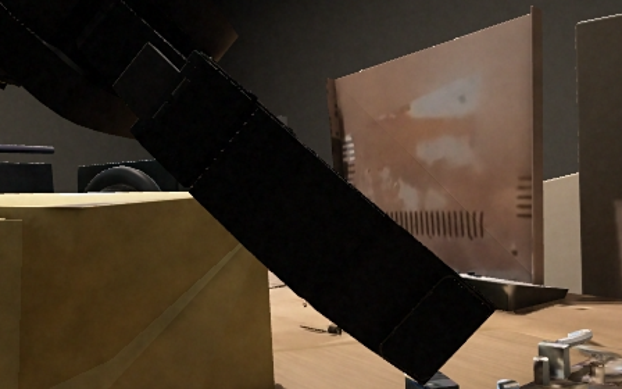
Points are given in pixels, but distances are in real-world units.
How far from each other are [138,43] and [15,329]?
0.761ft

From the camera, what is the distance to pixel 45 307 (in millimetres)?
314

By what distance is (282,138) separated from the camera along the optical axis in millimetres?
118

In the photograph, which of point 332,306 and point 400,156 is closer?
point 332,306

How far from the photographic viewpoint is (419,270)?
12.4cm

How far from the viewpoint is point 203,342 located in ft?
1.223

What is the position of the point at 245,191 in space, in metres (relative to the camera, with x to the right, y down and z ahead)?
(-0.014, -0.001, 0.118)

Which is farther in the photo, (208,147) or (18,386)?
(18,386)

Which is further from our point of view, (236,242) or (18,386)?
(236,242)

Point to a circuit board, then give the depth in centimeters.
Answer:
(547,361), 40.3 centimeters

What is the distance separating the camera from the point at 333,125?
102.6 centimetres

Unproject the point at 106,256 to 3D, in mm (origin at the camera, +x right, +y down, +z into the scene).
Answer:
(-128, 39, 340)

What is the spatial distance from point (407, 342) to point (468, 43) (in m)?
0.755

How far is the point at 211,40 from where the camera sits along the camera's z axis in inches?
7.68

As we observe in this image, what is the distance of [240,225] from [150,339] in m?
0.255

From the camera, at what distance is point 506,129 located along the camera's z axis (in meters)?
0.751

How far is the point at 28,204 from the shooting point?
1.093ft

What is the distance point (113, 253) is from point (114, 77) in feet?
0.722
